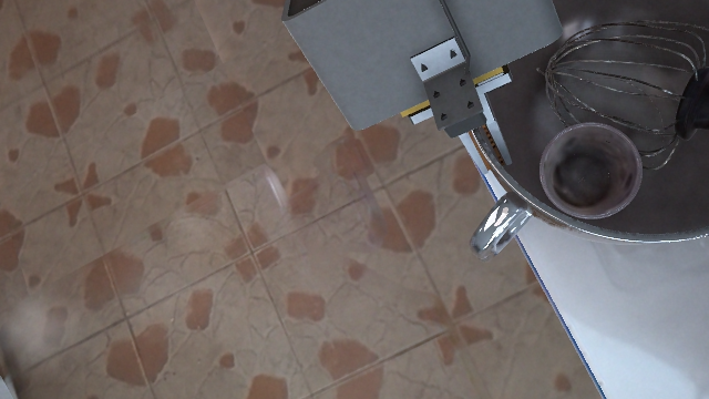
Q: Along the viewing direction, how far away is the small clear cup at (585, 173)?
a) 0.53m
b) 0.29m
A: a
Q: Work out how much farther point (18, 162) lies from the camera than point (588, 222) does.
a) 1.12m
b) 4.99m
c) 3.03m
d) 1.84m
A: a
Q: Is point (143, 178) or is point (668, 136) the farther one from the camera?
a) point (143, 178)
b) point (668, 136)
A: a
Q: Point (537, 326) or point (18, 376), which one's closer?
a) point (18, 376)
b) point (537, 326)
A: b
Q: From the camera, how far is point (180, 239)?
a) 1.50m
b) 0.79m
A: a
